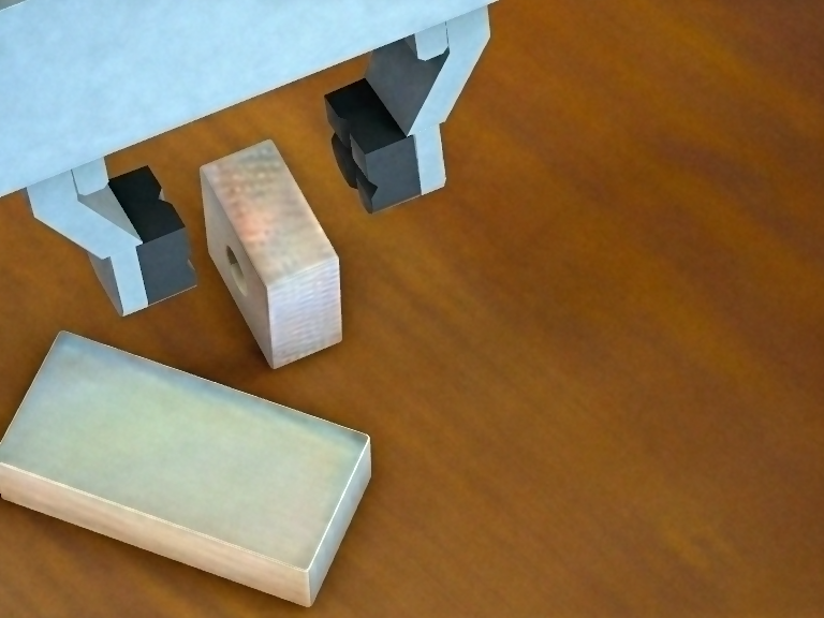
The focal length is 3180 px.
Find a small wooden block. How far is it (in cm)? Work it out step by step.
Pixel: (263, 194)
Endpoints: (221, 158), (324, 348)
Size in the image = √((324 - 221)² + (348 - 158)²) = 216 px
Real size ≈ 4.0 cm
Depth = focal length · real size / size in the image = 3180 · 4.0 / 216 = 58.9 cm
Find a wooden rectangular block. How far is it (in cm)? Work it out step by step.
Pixel: (284, 491)
Endpoints: (19, 407), (348, 525)
Size in the image = √((348 - 19)² + (525 - 407)²) = 350 px
Real size ≈ 6.2 cm
Depth = focal length · real size / size in the image = 3180 · 6.2 / 350 = 56.3 cm
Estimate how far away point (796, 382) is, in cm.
58.4
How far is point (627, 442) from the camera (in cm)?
57.7
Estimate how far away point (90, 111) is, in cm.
50.6
